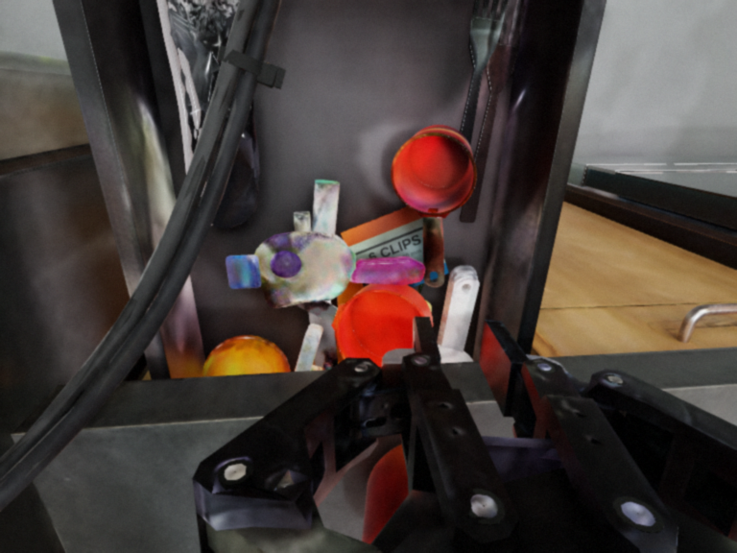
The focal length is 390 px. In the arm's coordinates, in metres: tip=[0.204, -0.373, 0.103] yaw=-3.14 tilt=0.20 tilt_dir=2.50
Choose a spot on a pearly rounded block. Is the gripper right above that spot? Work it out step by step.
Pearly rounded block: at (307, 271)
Spot straight below the gripper: (393, 231)
Gap right in the image ≈ -0.066 m
Gap up in the image ≈ -0.019 m
Image right, in the arm's axes = (cos(yaw), sin(yaw)) = (cos(-3.14), sin(-3.14)) = (-1.000, -0.002)
Image up, in the arm's axes = (-sin(yaw), cos(yaw)) = (0.002, -1.000)
Move = gap right · image right + gap up · image up = -0.066 · (-1.000, -0.002) + (-0.019) · (0.002, -1.000) = (0.066, 0.019) m
Goal = tip + move = (0.204, -0.373) + (0.066, 0.019) = (0.270, -0.354) m
Distance to move = √(0.066² + 0.019²) = 0.069 m
Lined up (within 0.02 m)? 0.069 ≥ 0.02, so no
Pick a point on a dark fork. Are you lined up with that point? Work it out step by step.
Dark fork: at (510, 53)
Spot straight below the gripper: (393, 231)
Gap right in the image ≈ 0.080 m
Gap up in the image ≈ 0.127 m
Image right, in the arm's axes = (cos(yaw), sin(yaw)) = (cos(-3.14), sin(-3.14)) = (-1.000, -0.002)
Image up, in the arm's axes = (-sin(yaw), cos(yaw)) = (0.002, -1.000)
Move = gap right · image right + gap up · image up = 0.080 · (-1.000, -0.002) + 0.127 · (0.002, -1.000) = (-0.080, -0.127) m
Goal = tip + move = (0.204, -0.373) + (-0.080, -0.127) = (0.124, -0.500) m
Distance to move = √((-0.080)² + (-0.127)²) = 0.150 m
Lined up (within 0.02 m)? 0.150 ≥ 0.02, so no
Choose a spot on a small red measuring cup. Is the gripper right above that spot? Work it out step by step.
Small red measuring cup: at (432, 157)
Spot straight below the gripper: (393, 231)
Gap right in the image ≈ 0.028 m
Gap up in the image ≈ 0.056 m
Image right, in the arm's axes = (cos(yaw), sin(yaw)) = (cos(-3.14), sin(-3.14)) = (-1.000, -0.002)
Image up, in the arm's axes = (-sin(yaw), cos(yaw)) = (0.002, -1.000)
Move = gap right · image right + gap up · image up = 0.028 · (-1.000, -0.002) + 0.056 · (0.002, -1.000) = (-0.028, -0.056) m
Goal = tip + move = (0.204, -0.373) + (-0.028, -0.056) = (0.176, -0.429) m
Distance to move = √((-0.028)² + (-0.056)²) = 0.063 m
Lined up (within 0.02 m)? 0.063 ≥ 0.02, so no
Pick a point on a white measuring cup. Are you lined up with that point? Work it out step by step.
White measuring cup: at (463, 284)
Spot straight below the gripper: (393, 231)
Gap right in the image ≈ 0.056 m
Gap up in the image ≈ -0.039 m
Image right, in the arm's axes = (cos(yaw), sin(yaw)) = (cos(-3.14), sin(-3.14)) = (-1.000, -0.002)
Image up, in the arm's axes = (-sin(yaw), cos(yaw)) = (0.002, -1.000)
Move = gap right · image right + gap up · image up = 0.056 · (-1.000, -0.002) + (-0.039) · (0.002, -1.000) = (-0.056, 0.039) m
Goal = tip + move = (0.204, -0.373) + (-0.056, 0.039) = (0.148, -0.334) m
Distance to move = √((-0.056)² + 0.039²) = 0.068 m
Lined up (within 0.02 m)? 0.068 ≥ 0.02, so no
